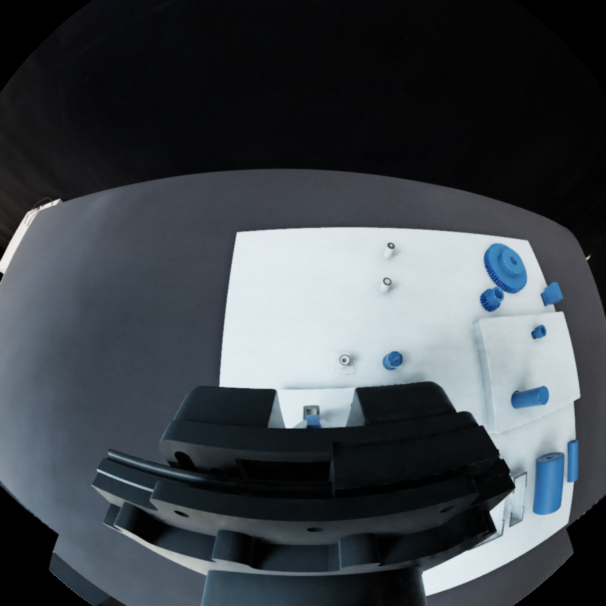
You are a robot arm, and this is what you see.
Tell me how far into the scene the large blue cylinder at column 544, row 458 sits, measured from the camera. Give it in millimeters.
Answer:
about 131 mm
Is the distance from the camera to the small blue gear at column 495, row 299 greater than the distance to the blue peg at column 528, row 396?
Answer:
yes
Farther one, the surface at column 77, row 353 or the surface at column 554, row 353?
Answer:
the surface at column 77, row 353
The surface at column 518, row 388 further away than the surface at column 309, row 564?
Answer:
yes
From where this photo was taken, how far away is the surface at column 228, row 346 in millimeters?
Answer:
about 209 mm
